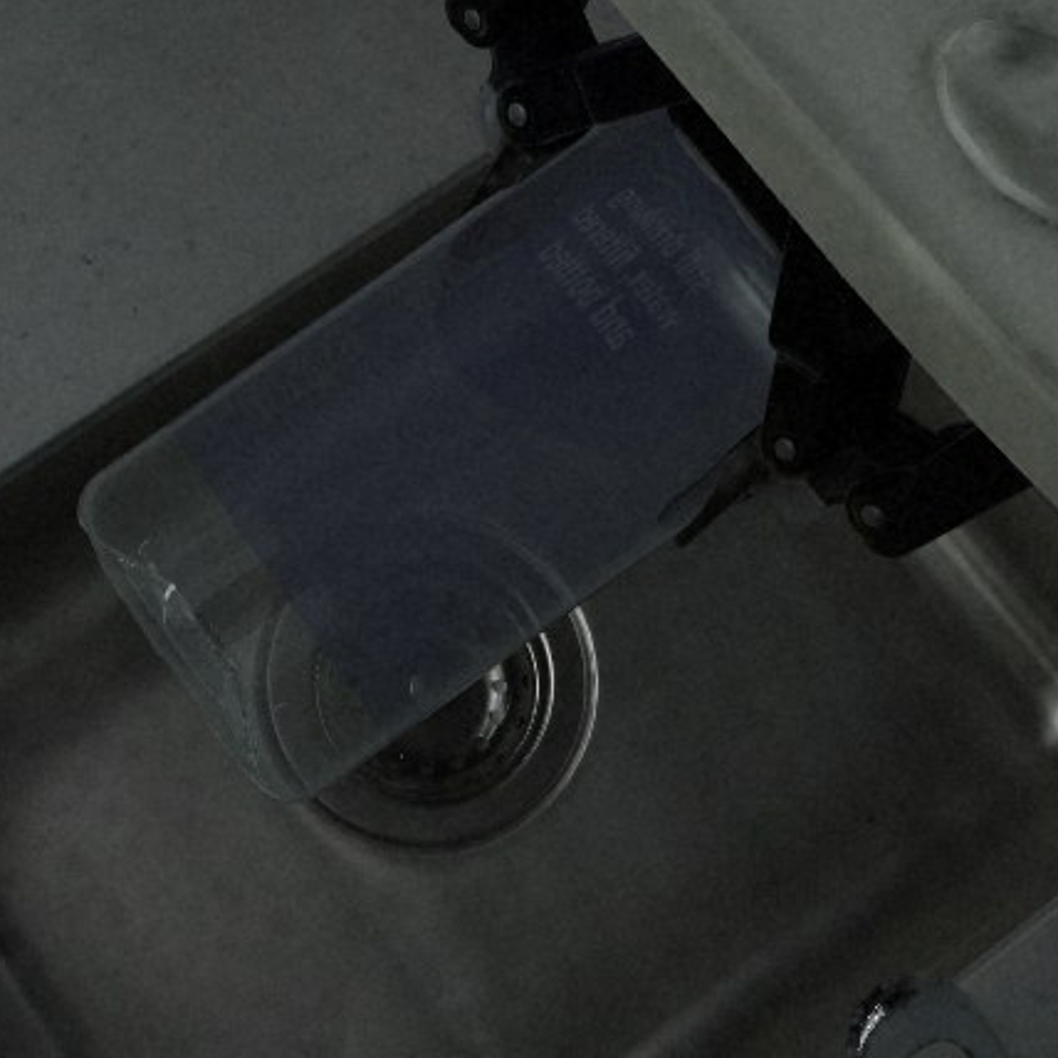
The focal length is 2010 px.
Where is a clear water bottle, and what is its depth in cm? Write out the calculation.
Position in the image: (260, 545)
Edges: (351, 294), (575, 607)
Span in the image = sqrt((575 - 351)**2 + (607 - 294)**2) = 385 px
True span ~ 7.0 cm
Depth = focal length * true span / span in the image = 2010 * 7.0 / 385 = 36.5 cm
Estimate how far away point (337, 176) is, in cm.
60.4
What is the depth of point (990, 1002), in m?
0.537
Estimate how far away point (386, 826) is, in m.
0.698
